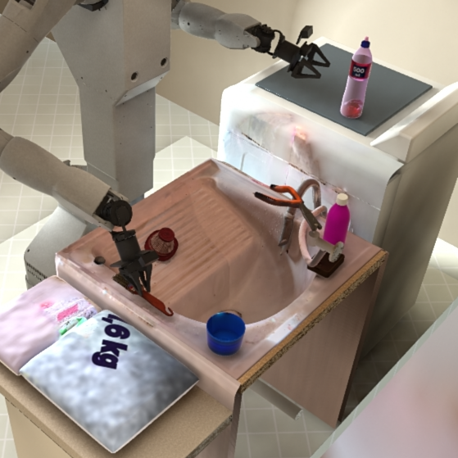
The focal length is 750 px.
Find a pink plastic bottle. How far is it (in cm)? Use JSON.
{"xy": [358, 95], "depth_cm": 230.5}
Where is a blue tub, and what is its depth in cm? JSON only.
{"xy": [220, 327], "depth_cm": 189.3}
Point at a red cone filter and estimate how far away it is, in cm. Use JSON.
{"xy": [166, 247], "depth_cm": 216.1}
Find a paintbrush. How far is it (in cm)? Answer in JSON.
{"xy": [150, 299], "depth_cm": 193.7}
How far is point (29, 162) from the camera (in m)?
1.866
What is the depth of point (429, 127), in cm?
221.6
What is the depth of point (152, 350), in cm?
186.2
